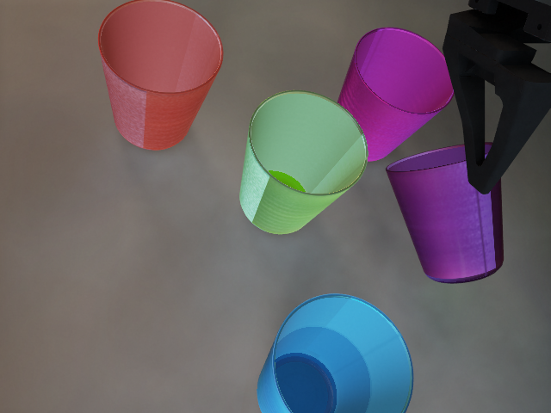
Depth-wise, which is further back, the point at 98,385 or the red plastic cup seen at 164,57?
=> the red plastic cup seen at 164,57
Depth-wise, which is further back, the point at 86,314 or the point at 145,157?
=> the point at 145,157
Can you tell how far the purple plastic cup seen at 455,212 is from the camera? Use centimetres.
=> 36.7 centimeters
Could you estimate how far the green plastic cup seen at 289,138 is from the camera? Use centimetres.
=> 40.3 centimeters
